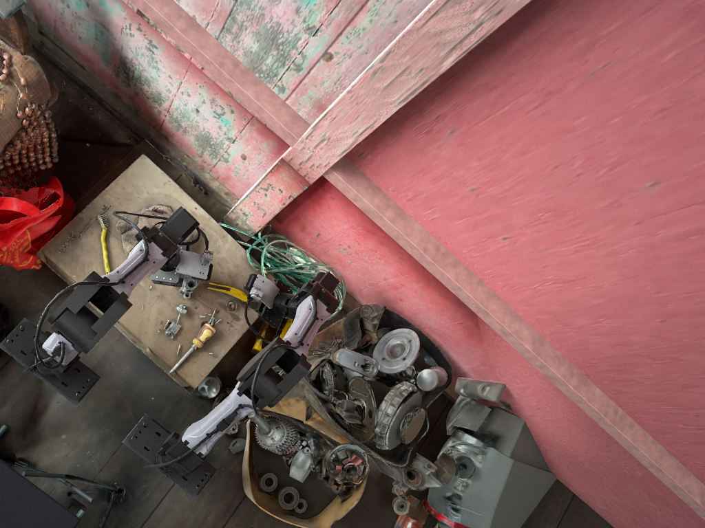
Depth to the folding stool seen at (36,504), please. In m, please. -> 1.63m
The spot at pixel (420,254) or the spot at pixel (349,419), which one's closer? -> the spot at pixel (420,254)
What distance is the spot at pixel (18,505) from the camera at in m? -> 1.61m
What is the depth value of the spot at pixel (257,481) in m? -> 1.96m
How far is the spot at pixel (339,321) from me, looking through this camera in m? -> 2.08m
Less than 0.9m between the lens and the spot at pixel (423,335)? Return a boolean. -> false
